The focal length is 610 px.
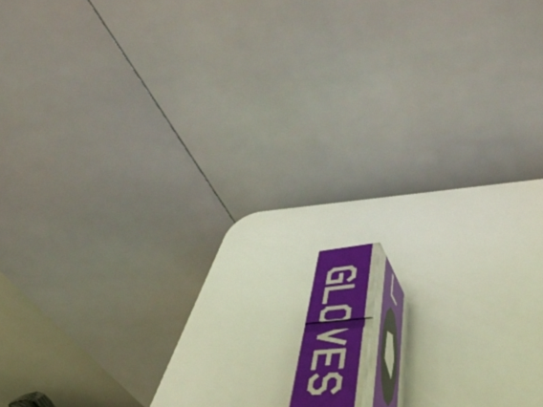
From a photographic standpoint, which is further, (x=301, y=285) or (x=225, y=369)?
(x=301, y=285)

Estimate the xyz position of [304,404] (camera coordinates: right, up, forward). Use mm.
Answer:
(18, -110, 332)

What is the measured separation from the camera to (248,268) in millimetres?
539

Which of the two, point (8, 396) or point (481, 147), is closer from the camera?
point (481, 147)

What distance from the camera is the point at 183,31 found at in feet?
1.542

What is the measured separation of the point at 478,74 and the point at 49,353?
1107 millimetres

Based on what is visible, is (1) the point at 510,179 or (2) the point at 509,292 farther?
(1) the point at 510,179

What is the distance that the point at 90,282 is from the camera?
2.598ft

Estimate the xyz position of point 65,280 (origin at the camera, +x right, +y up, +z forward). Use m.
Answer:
(-0.273, -0.102, 0.805)

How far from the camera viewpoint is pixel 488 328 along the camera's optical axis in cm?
39.7

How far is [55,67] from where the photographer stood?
53.5 centimetres

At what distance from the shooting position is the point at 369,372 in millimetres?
334

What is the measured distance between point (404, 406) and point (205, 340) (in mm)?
181

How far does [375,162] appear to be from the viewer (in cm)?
51.1

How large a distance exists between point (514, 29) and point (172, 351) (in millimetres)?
650

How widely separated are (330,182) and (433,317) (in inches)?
6.59

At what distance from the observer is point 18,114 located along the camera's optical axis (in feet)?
1.947
